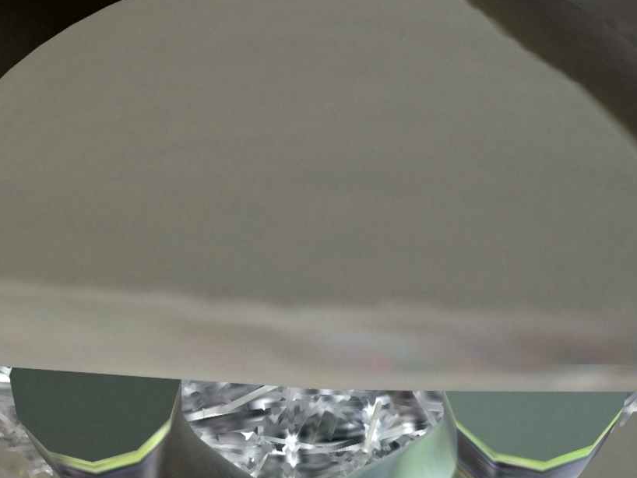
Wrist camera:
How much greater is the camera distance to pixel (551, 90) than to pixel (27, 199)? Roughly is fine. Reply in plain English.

From the viewpoint, pixel (551, 90) is farther than pixel (27, 199) by approximately 0.03 m.

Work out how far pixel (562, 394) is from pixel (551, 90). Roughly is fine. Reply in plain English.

The direct distance between pixel (562, 394) and pixel (551, 90) works out to 0.04 m.

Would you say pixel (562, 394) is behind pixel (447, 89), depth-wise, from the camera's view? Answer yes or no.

No

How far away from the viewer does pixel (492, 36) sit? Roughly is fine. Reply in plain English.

The scene depth at pixel (492, 36) is 0.12 m.

